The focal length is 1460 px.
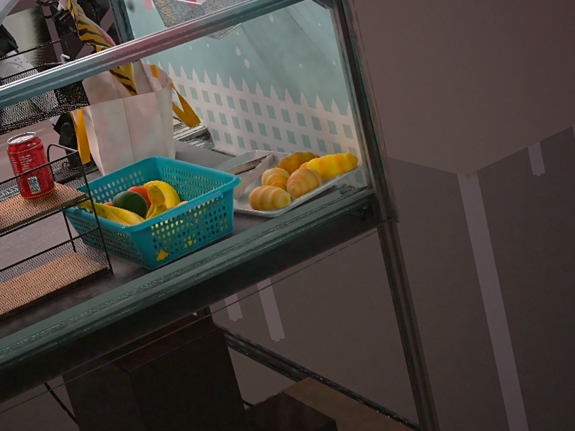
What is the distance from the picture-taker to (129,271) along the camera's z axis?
2725 mm

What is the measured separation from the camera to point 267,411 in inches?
128.02

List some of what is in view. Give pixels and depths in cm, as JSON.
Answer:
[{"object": "striped bread roll", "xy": [271, 201], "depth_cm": 279.0}, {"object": "yellow striped bread", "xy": [323, 166], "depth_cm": 290.1}, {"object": "blue basket", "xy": [144, 246], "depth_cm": 266.4}, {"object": "black wire mesh basket", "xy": [17, 123], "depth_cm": 258.5}, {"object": "black wire shelf", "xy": [46, 280], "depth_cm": 273.6}]

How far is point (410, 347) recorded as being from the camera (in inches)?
118.29

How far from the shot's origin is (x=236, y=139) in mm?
3398

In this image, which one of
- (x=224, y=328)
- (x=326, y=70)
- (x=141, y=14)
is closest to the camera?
(x=326, y=70)

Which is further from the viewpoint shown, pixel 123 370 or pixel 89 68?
pixel 123 370

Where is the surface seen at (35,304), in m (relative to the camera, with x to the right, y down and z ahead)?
(-0.463, 0.163, 2.682)

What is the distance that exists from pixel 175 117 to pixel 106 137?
556 millimetres

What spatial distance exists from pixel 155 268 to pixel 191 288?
0.124 metres

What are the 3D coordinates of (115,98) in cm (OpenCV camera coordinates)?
(-39.2, -26.6, 331.5)

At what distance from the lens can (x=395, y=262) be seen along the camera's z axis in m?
2.940

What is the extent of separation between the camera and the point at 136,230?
2.627 m

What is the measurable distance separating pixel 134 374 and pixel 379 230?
0.575 m

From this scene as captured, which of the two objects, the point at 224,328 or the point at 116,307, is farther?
the point at 224,328

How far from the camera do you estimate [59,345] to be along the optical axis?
2.588 meters

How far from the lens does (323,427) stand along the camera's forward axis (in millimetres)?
3133

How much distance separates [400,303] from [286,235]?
1.033 ft
